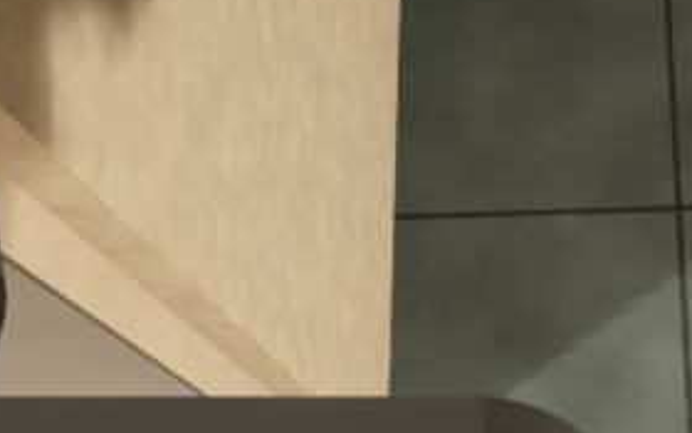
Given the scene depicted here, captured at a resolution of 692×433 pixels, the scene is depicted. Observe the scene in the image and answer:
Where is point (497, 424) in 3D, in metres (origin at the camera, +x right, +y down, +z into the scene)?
(0.006, 0.007, 0.050)

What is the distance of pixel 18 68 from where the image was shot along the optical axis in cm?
34.2

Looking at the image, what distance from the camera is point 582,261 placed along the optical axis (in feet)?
2.767

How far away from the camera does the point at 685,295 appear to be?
824mm

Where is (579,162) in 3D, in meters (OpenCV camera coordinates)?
(0.149, -0.035, 0.864)

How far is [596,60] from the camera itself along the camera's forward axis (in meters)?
0.885

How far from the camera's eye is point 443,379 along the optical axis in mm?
837

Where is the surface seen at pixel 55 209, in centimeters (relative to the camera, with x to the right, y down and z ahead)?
(-8.4, -0.2, 40.3)

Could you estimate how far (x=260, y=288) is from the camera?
22.01 inches

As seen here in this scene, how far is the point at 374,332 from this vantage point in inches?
31.51

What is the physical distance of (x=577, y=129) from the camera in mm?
872

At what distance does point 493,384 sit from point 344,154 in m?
0.190

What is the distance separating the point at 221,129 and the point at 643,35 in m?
0.453

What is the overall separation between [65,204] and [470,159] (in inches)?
20.03

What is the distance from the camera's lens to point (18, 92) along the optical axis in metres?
0.342
